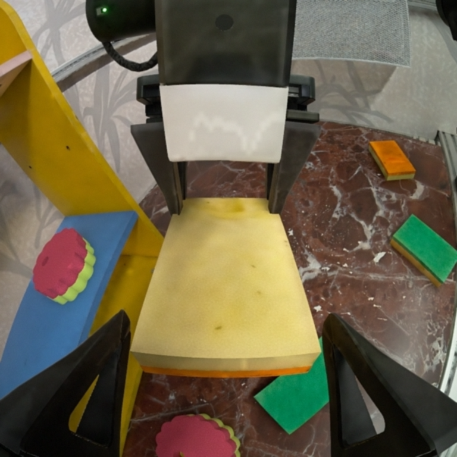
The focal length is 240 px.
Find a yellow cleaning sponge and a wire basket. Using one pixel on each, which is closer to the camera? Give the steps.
Yellow cleaning sponge: pixel (241, 281), depth ≈ 10.3 cm
Wire basket: pixel (404, 65), depth ≈ 31.9 cm
Compare the depths: 10.3 < 31.9
Answer: yellow cleaning sponge
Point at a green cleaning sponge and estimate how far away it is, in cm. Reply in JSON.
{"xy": [438, 265], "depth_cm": 25.4}
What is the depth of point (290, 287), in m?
0.10
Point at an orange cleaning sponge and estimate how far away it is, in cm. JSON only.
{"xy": [390, 168], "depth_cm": 39.3}
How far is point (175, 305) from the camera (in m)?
0.09
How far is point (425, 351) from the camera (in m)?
0.21
